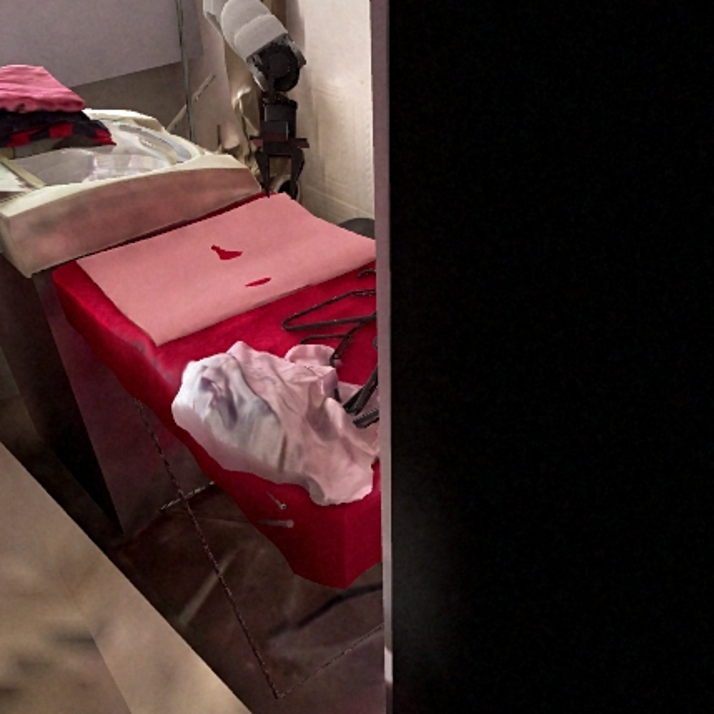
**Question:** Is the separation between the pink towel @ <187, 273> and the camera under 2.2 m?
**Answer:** yep

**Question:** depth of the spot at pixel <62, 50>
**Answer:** 2.5 m

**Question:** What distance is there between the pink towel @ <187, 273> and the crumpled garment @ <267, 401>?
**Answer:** 0.5 m

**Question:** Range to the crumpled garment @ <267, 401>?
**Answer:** 1.0 m

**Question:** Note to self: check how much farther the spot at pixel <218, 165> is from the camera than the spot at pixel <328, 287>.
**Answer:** 0.3 m

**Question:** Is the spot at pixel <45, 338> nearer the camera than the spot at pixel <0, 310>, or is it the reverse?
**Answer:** the spot at pixel <45, 338>

